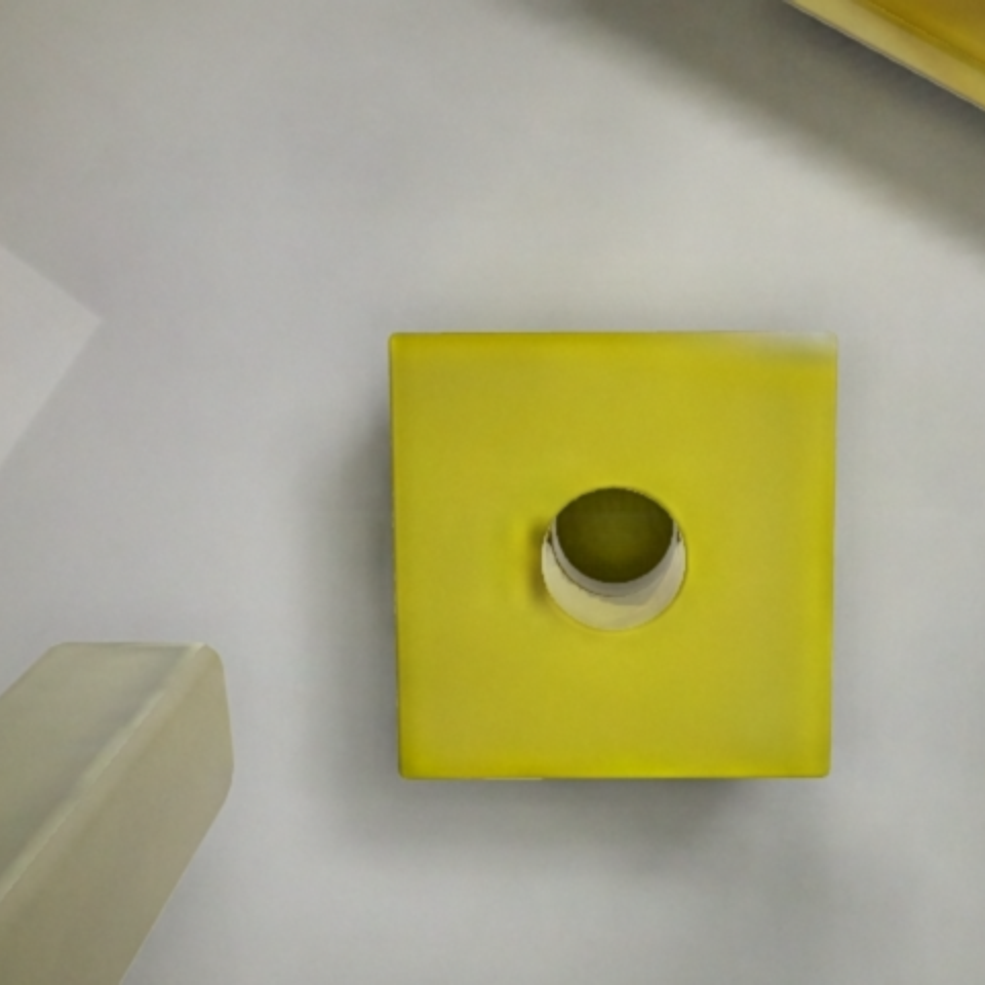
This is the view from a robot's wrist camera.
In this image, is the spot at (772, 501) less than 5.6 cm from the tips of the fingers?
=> Yes
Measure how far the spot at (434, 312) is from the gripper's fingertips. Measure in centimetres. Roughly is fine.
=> 6
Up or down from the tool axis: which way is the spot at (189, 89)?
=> up
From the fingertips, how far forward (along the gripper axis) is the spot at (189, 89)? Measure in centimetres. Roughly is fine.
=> 6
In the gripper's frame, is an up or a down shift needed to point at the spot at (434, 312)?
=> up
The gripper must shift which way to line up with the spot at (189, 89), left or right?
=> left
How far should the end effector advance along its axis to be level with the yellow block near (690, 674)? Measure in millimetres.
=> 12
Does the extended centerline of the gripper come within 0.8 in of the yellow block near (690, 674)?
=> Yes
